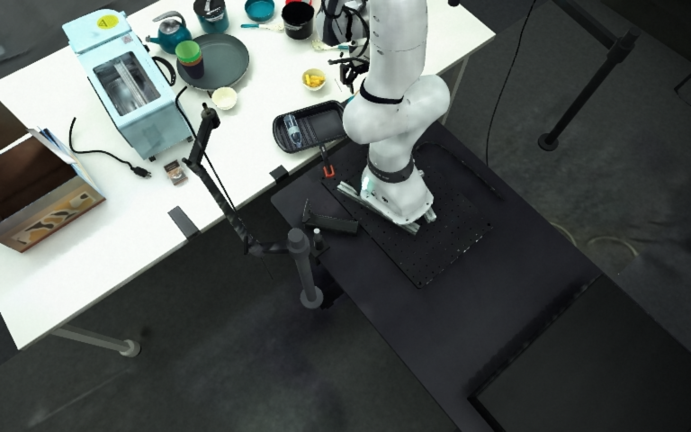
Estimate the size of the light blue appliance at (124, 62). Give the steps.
Actual size ≈ 48.2 cm
Edge pixels: (95, 11), (172, 145)
Size in the image = √((172 - 95)² + (145 - 11)²) = 155 px
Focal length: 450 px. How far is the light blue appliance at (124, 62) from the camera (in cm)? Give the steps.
Distance = focal length · actual size / size in the image = 450 · 48.2 / 155 = 139.9 cm
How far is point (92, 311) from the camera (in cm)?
201.5
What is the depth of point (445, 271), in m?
1.27
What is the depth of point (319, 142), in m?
1.43
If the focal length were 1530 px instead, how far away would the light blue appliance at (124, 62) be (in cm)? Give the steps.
Distance = focal length · actual size / size in the image = 1530 · 48.2 / 155 = 475.8 cm
